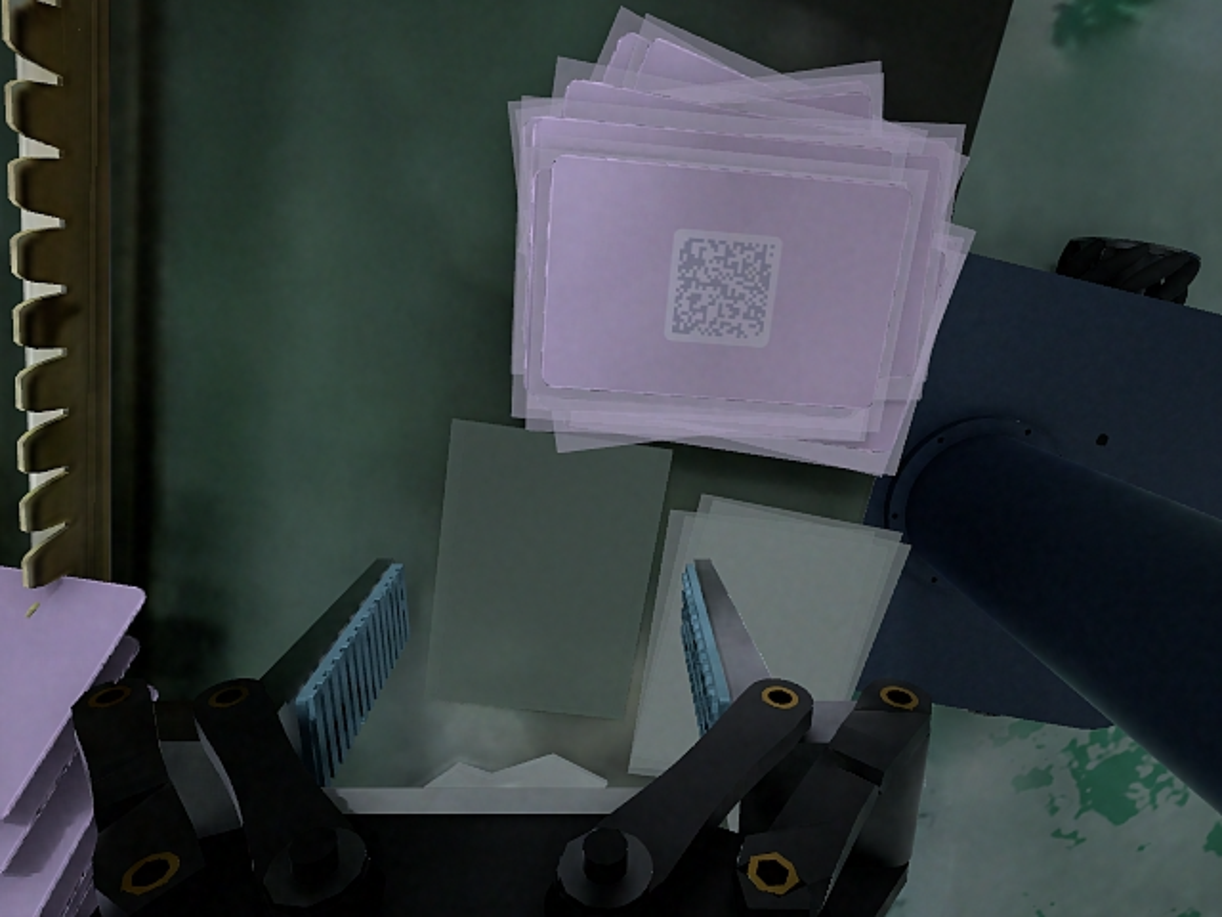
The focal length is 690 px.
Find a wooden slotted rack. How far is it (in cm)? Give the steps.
Pixel: (75, 234)
Edges: (22, 294), (110, 294)
Size in the image = 110 - 22 = 88 px
Real size ≈ 2.1 cm
Distance = focal length · real size / size in the image = 690 · 2.1 / 88 = 16.5 cm
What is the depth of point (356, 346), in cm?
18.9
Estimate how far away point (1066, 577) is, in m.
0.484
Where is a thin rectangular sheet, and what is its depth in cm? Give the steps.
Pixel: (547, 597)
Edges: (437, 558), (648, 581)
Size in the image = √((648 - 437)² + (581 - 558)²) = 212 px
Real size ≈ 6.4 cm
Distance = focal length · real size / size in the image = 690 · 6.4 / 212 = 20.8 cm
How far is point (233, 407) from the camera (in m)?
0.191
